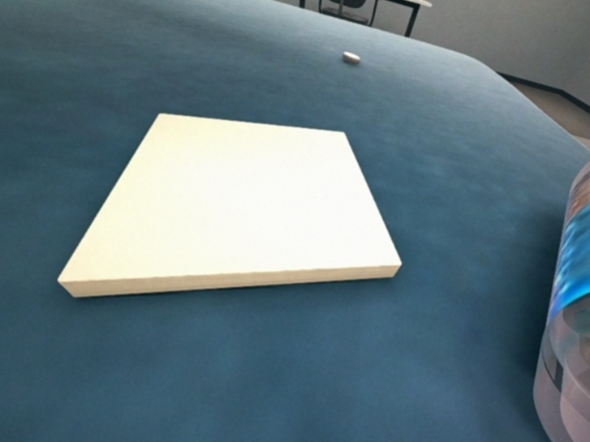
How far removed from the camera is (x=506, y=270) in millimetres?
79

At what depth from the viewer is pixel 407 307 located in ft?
0.221

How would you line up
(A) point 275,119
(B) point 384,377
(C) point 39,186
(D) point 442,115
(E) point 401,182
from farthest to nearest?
(D) point 442,115
(A) point 275,119
(E) point 401,182
(C) point 39,186
(B) point 384,377

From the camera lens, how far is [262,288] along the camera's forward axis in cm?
7.0

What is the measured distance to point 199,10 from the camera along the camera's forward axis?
301 millimetres

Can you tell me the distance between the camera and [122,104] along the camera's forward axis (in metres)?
0.132

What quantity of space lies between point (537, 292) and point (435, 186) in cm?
5.7

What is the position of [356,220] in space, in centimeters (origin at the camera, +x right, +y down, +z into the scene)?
(2.1, 0.0, 8.0)

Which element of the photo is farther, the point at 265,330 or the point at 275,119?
the point at 275,119

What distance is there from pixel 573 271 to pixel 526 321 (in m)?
0.026

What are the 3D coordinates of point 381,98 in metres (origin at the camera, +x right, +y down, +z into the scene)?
(0.068, -0.093, 0.188)

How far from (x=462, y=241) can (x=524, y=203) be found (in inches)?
2.25

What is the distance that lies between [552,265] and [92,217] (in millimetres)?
154

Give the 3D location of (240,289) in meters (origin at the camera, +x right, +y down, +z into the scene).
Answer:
(-0.013, 0.018, 0.069)

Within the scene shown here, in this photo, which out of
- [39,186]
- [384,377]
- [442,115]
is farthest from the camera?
[442,115]

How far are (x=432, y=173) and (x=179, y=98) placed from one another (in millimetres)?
135

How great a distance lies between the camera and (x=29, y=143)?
104 millimetres

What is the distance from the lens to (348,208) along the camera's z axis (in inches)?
3.28

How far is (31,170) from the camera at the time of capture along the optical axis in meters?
0.094

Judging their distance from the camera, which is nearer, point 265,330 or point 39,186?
point 265,330

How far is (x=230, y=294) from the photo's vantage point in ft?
0.223

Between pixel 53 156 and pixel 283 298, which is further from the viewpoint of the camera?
pixel 53 156

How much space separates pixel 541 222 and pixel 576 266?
0.236 ft
